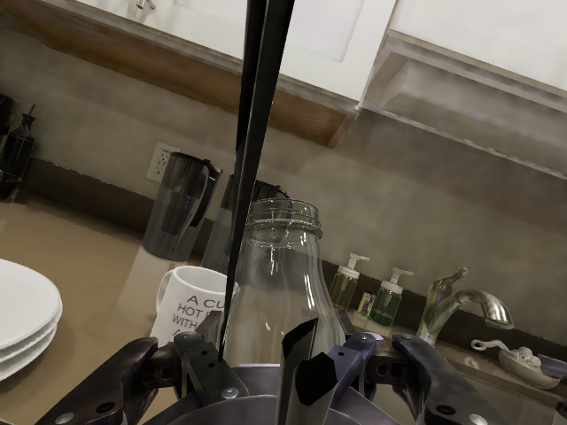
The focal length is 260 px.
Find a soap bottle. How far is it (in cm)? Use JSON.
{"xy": [345, 278], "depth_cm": 72.2}
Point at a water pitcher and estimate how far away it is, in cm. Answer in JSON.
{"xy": [179, 197], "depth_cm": 62.6}
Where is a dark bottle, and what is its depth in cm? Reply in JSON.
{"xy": [14, 165], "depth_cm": 77.1}
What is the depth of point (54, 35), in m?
0.75
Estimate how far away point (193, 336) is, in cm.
13.3
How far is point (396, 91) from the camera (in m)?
0.58
